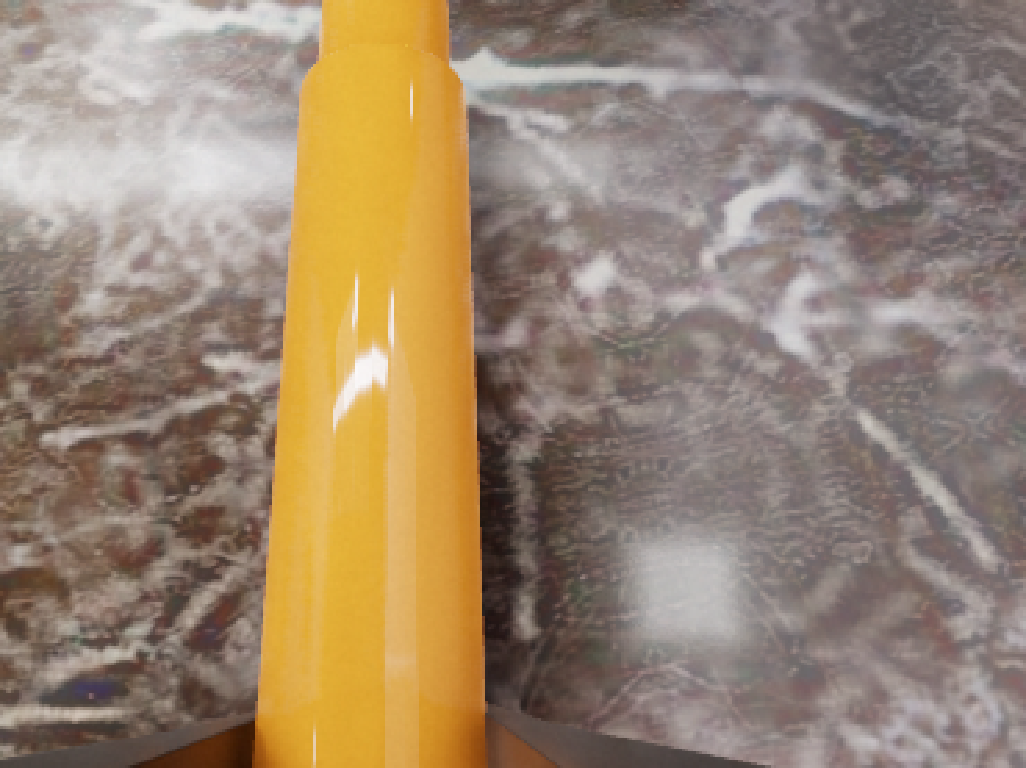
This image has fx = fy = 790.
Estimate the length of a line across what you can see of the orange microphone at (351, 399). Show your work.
Real size ≈ 3.1 cm
Edge pixels: (280, 399), (476, 399)
Size in pixels = 476 - 280 = 196 px
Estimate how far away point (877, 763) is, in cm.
15.4
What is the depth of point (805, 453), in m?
0.164
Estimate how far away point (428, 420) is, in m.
0.117
